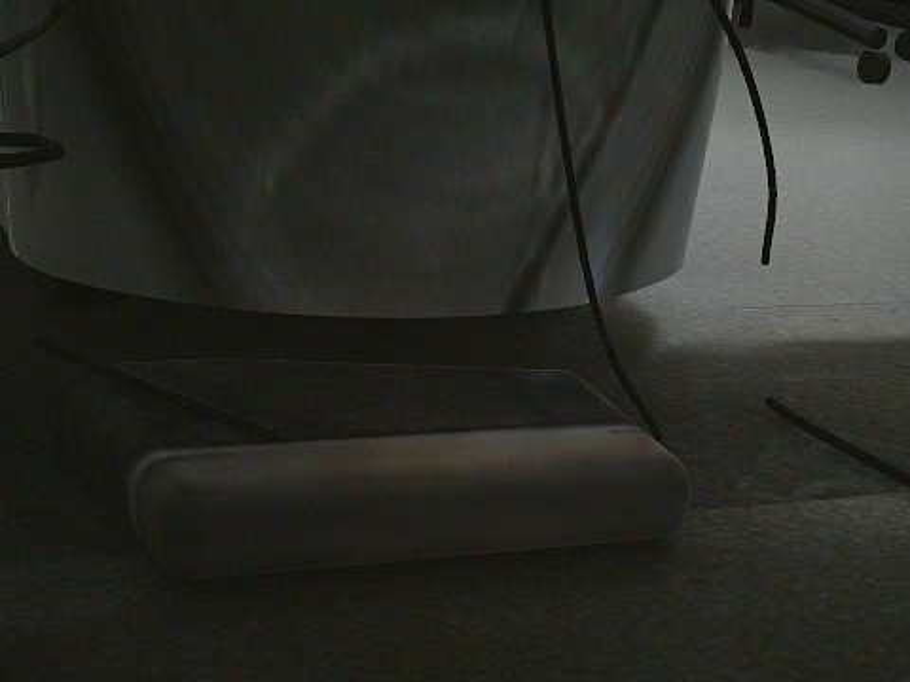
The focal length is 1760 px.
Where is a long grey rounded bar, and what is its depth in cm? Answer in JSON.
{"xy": [383, 463], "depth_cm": 97.0}
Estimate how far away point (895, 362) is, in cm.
143.7
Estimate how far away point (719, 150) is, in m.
2.215
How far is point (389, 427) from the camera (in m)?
1.023
